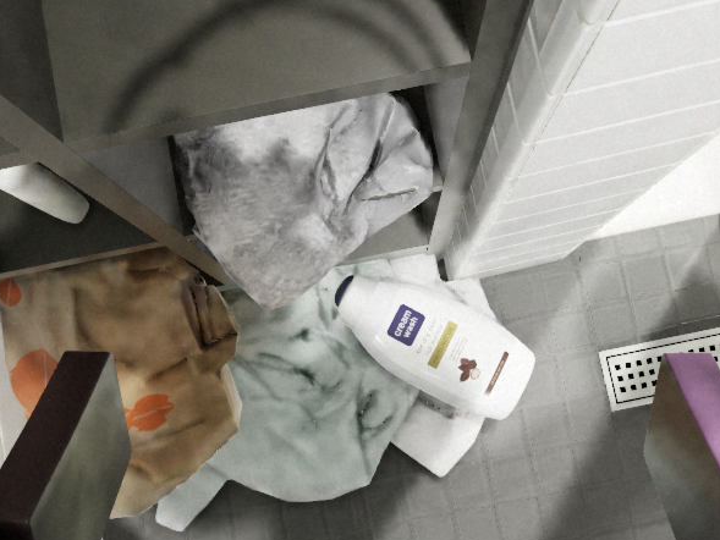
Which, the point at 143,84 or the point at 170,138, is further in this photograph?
the point at 170,138

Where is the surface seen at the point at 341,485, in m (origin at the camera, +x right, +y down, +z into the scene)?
(-0.020, 0.241, 0.982)

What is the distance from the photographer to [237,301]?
928 mm

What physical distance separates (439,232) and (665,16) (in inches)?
21.06

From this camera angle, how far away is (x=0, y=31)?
0.366 m

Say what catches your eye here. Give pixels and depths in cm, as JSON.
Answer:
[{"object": "white bottle", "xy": [426, 337], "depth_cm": 94.6}]

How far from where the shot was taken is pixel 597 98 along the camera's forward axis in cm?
40.4

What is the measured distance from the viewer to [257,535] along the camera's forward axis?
101.8cm

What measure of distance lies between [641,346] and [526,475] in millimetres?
202

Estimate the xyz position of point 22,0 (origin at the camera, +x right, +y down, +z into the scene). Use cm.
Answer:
(-14.9, -11.9, 40.1)

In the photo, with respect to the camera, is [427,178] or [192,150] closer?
[192,150]

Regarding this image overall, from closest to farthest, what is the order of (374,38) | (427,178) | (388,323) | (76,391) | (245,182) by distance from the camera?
(76,391), (374,38), (245,182), (427,178), (388,323)

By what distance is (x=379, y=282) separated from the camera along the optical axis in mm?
949

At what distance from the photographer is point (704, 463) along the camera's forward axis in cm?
11.5

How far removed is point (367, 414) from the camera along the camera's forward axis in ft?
3.199

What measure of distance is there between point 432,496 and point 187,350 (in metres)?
0.375

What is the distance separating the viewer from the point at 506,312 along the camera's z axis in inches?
40.79

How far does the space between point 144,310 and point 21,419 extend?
21.1 centimetres
